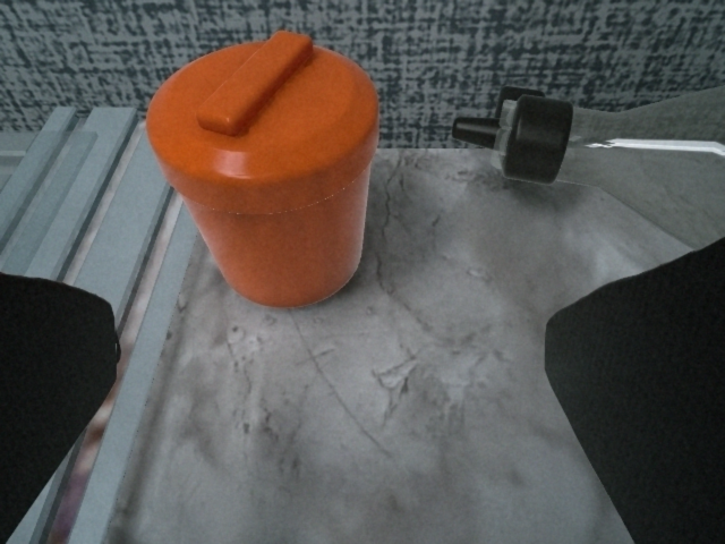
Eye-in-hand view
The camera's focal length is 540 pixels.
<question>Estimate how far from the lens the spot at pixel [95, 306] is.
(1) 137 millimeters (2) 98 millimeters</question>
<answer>(2) 98 millimeters</answer>
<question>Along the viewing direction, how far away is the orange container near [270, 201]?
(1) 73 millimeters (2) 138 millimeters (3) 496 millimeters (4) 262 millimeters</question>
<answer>(2) 138 millimeters</answer>
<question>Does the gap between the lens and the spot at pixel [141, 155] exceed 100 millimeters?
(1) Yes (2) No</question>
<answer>(1) Yes</answer>
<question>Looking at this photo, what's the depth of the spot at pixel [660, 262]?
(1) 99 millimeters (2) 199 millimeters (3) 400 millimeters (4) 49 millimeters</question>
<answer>(2) 199 millimeters</answer>
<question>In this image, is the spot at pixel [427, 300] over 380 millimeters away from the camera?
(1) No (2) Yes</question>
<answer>(1) No</answer>
